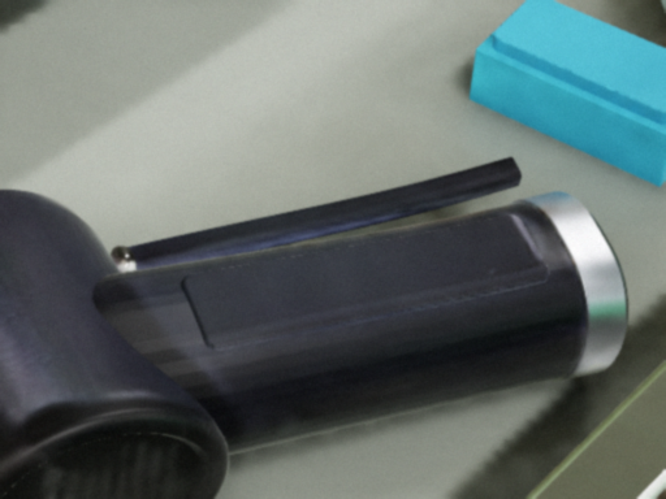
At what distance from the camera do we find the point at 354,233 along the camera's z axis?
0.486m

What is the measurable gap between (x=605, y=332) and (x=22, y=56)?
207mm

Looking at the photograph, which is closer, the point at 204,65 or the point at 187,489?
the point at 187,489

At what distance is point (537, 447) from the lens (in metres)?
0.436

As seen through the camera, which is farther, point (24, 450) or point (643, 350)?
point (643, 350)

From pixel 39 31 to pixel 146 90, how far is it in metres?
0.043

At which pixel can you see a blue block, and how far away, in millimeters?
(617, 91), 497 millimeters

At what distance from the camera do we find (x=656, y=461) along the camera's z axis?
0.336 meters

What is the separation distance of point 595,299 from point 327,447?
0.074 m

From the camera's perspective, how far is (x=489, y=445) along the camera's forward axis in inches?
17.14

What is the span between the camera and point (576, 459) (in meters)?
0.335

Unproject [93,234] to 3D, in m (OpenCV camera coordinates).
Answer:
(-0.056, -0.004, 0.414)

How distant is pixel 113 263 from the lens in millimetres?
414

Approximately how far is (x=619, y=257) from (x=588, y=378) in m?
0.046

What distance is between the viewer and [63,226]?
40.4cm

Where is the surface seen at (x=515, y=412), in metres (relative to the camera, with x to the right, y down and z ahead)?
(0.046, 0.041, 0.443)

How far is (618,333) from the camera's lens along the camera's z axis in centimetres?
42.7

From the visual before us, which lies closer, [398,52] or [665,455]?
[665,455]
